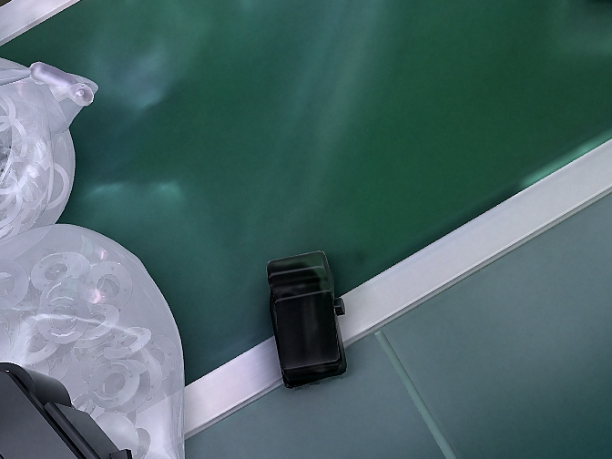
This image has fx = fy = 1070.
the black box at x=318, y=340 camera depth:
0.924 meters.
est. distance the black box at x=318, y=340 to point x=566, y=370:
0.214 meters.
point x=260, y=445 z distance from camera:
0.935 meters.
depth at point x=347, y=420:
0.930 meters.
point x=318, y=266 depth:
0.934 meters.
point x=566, y=370 camera distance:
0.915 meters.
